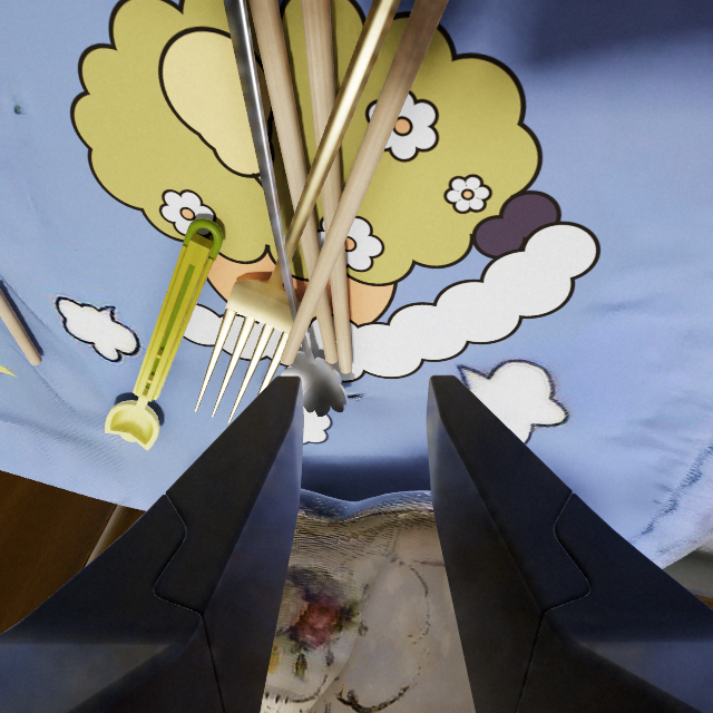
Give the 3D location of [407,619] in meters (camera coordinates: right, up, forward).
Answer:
(0.018, -0.096, 0.231)

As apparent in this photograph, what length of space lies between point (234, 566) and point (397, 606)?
0.187 metres

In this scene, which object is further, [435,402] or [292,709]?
[292,709]

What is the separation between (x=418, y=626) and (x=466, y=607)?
159mm

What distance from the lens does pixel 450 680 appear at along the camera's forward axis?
0.214 metres

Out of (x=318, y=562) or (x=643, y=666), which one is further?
(x=318, y=562)

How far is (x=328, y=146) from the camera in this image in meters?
0.157

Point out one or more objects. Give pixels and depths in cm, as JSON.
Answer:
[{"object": "wooden chopstick", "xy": [420, 36], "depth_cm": 13.2}, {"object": "gold fork", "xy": [380, 28], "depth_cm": 13.6}, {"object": "single wooden stick", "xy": [5, 310], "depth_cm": 24.4}, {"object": "silver flower-shaped spoon", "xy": [241, 51], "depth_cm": 14.5}]

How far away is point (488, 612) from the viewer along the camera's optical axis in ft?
0.242

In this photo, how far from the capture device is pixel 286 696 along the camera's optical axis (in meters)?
0.233

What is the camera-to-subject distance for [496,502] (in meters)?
0.071

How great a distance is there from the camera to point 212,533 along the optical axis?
0.218 ft

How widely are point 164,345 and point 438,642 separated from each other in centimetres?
14.7

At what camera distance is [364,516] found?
0.272 m

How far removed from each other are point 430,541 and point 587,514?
0.648 ft

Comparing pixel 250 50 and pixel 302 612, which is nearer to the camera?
pixel 250 50

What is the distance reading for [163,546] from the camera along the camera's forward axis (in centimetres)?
6.5

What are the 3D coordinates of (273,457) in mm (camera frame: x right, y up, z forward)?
(-10, -13, 80)
